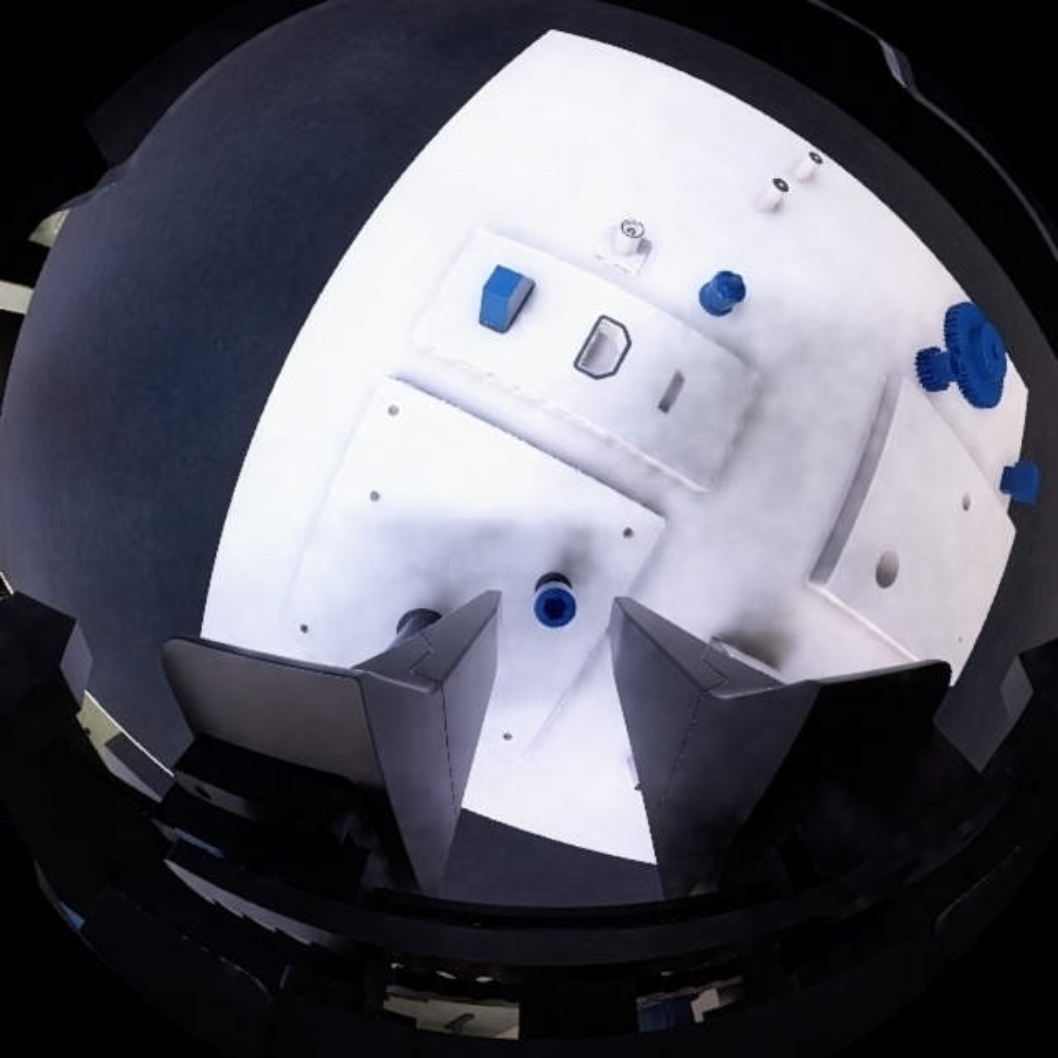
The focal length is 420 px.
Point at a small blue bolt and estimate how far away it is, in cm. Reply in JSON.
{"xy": [556, 595], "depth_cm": 12.2}
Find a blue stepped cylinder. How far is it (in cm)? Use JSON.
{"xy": [726, 281], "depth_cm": 12.0}
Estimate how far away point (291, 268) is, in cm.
14.0
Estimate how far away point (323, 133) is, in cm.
12.8
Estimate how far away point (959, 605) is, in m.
0.135
